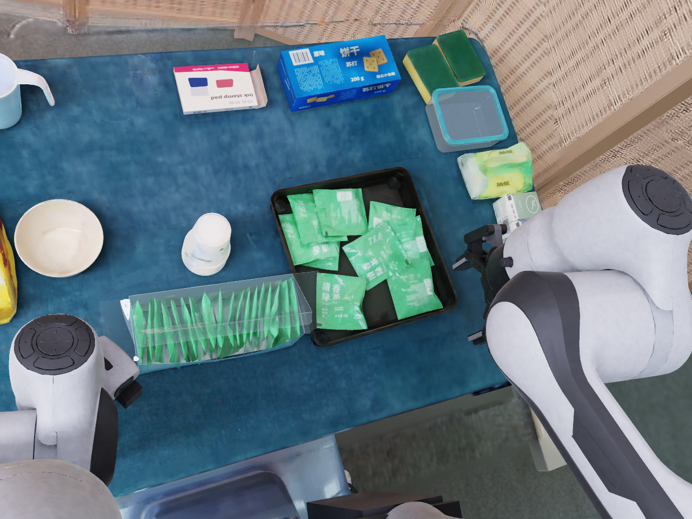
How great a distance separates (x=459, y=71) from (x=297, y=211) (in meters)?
0.465

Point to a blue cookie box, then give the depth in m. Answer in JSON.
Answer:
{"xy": [318, 81], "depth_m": 1.180}

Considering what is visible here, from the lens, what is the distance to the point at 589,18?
52.60 inches

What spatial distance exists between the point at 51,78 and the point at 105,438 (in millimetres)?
700

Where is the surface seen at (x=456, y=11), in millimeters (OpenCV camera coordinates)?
(298, -667, 1782)

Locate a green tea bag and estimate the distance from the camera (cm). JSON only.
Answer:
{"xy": [418, 289], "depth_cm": 115.7}

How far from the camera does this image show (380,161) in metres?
1.230

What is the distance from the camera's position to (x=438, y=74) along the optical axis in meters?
1.292

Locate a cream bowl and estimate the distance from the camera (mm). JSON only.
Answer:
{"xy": [73, 226], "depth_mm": 1011}

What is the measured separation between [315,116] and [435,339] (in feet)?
1.503

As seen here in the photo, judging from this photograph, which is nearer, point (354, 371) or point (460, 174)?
point (354, 371)

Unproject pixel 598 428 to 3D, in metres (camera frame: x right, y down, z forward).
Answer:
(0.179, 0.120, 0.471)

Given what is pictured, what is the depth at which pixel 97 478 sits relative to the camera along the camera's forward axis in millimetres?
430

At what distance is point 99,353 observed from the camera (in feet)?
2.088

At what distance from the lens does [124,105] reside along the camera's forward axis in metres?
1.106

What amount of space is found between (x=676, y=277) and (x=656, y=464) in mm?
160

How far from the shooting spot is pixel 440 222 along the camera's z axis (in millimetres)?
1232

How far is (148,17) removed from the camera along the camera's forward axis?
1.899m

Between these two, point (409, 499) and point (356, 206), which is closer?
point (409, 499)

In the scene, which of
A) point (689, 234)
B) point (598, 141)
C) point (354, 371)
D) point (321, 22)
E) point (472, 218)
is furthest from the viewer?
point (321, 22)
